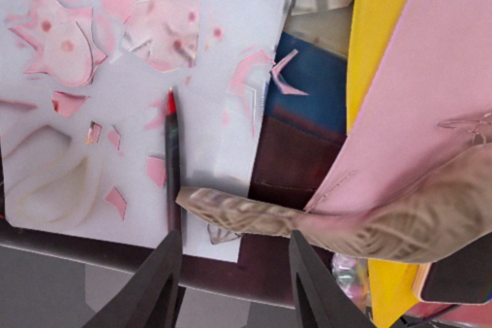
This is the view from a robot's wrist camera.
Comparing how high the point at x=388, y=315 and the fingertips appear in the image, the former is lower.
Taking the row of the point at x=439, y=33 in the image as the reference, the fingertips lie below it.
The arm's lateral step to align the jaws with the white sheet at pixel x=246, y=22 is 0.005 meters to the right.
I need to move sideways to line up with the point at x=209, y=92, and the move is 0.023 meters to the left.
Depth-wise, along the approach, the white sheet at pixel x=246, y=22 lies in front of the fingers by 0.132 meters.
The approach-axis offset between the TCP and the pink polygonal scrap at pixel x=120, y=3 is 0.139 meters.
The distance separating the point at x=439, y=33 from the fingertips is 0.191 meters.
